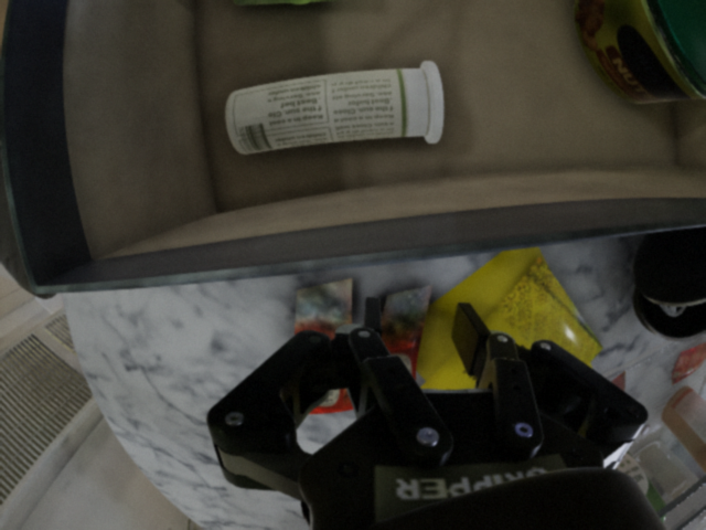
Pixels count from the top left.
[request] Estimate the distance from the camera to the surface at (490, 364).
[reply] 10.3 centimeters
[request] Which one's nearer, the small white tube at (350, 109) or the surface at (363, 444)?
[reply] The surface at (363, 444)
[request] i need the depth for the surface at (153, 54)
[reply] 9.8 centimeters
[request] Need the closer of the surface at (365, 336) and the surface at (68, 233) to the camera.
[reply] The surface at (68, 233)
[request] Can you measure the surface at (68, 233) to the small white tube at (350, 109)?
[reply] 10.4 centimeters
[request] between the surface at (343, 400) and the surface at (356, 25) which is further from camera
[reply] The surface at (343, 400)
[request] How far apart are the surface at (153, 54) and the surface at (343, 400) in real space, point to point?
[reply] 21.1 centimeters
